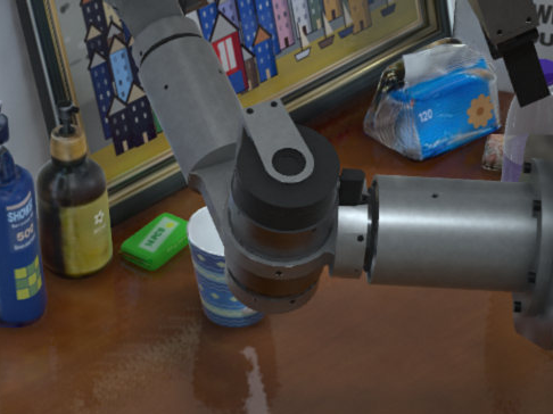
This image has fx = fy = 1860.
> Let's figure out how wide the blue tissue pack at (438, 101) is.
0.5 feet
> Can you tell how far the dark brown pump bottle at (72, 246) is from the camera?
Around 6.4 feet.
